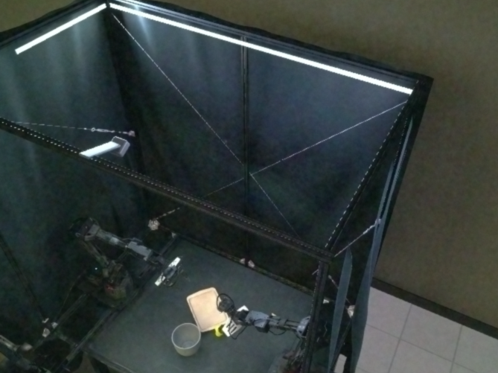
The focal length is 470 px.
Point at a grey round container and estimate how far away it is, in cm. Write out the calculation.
Location: (182, 340)
Endpoints: (186, 323), (186, 355)
Apparent size = 355 − 323 = 32 px
Actual size ≈ 13.8 cm
Distance from the camera = focal length × actual size / apparent size = 470 × 13.8 / 32 = 202.7 cm
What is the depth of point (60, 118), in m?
1.82
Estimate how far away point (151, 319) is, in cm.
223.4
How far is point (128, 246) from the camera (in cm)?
204.2
